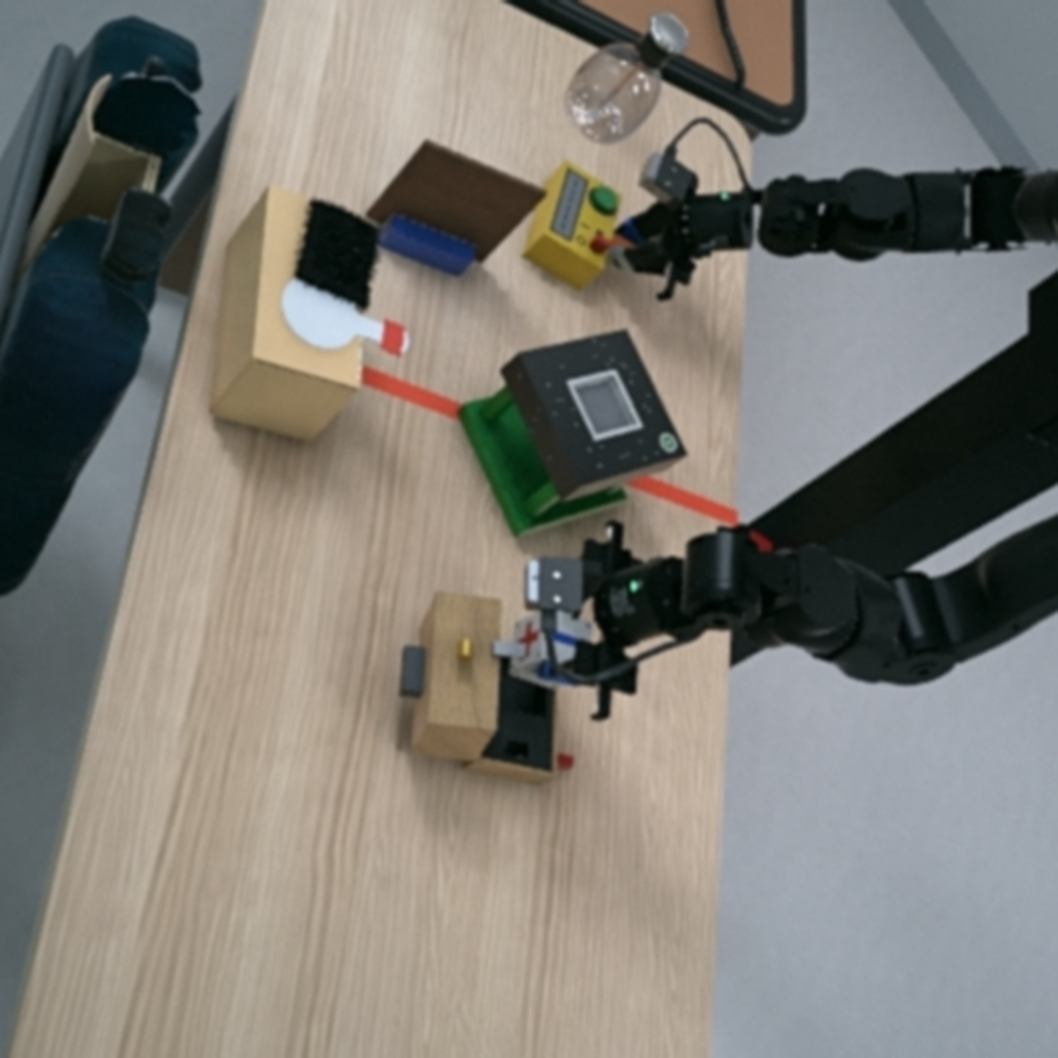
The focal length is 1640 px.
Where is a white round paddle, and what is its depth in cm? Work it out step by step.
Location: (327, 316)
Endpoints: (282, 303), (401, 352)
Span in the image = sqrt((401 - 282)^2 + (352 - 303)^2) = 129 px
True span: about 10.6 cm
Distance = focal length * true span / span in the image = 1640 * 10.6 / 129 = 134.8 cm
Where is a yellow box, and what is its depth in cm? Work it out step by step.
Location: (580, 254)
Endpoints: (557, 277), (589, 174)
Span in the image = sqrt((589 - 557)^2 + (277 - 174)^2) = 108 px
True span: about 11.3 cm
Distance = focal length * true span / span in the image = 1640 * 11.3 / 108 = 171.6 cm
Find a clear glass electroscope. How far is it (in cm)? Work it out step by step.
Location: (618, 104)
Endpoints: (577, 130), (643, 64)
Span in the image = sqrt((643 - 577)^2 + (130 - 64)^2) = 93 px
True span: about 10.1 cm
Distance = focal length * true span / span in the image = 1640 * 10.1 / 93 = 178.1 cm
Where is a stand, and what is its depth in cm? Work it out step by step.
Location: (547, 444)
Endpoints: (483, 468), (656, 388)
Span in the image = sqrt((656 - 483)^2 + (468 - 388)^2) = 191 px
True span: about 17.2 cm
Distance = focal length * true span / span in the image = 1640 * 17.2 / 191 = 147.7 cm
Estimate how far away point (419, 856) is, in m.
1.31
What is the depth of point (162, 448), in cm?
132.4
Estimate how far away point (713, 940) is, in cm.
143.7
